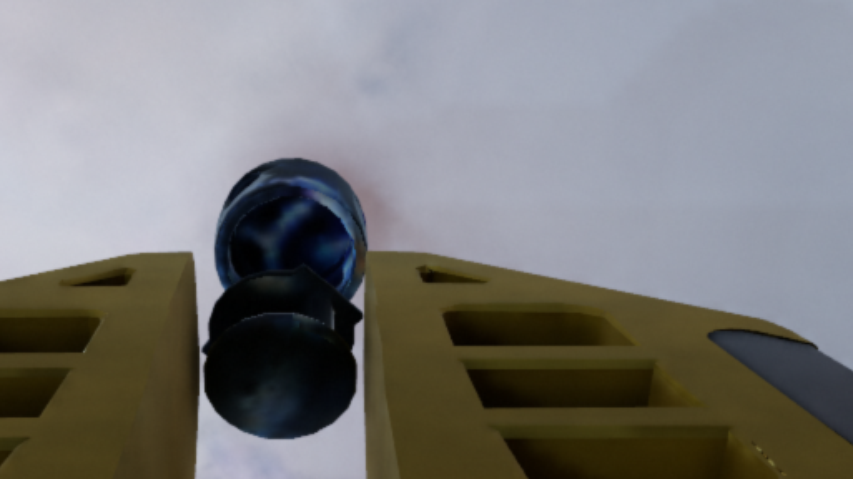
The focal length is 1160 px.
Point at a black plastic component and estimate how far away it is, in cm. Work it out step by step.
Position in the image: (265, 381)
Edges: (273, 438), (286, 269)
Size in pixels = √((286 − 273)² + (438 − 269)²) = 169 px
True size ≈ 1.5 cm
Depth = focal length × true size ÷ size in pixels = 1160 × 1.5 ÷ 169 = 10.3 cm
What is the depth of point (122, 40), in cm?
12.6
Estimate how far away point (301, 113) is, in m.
0.128
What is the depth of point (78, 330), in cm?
7.7
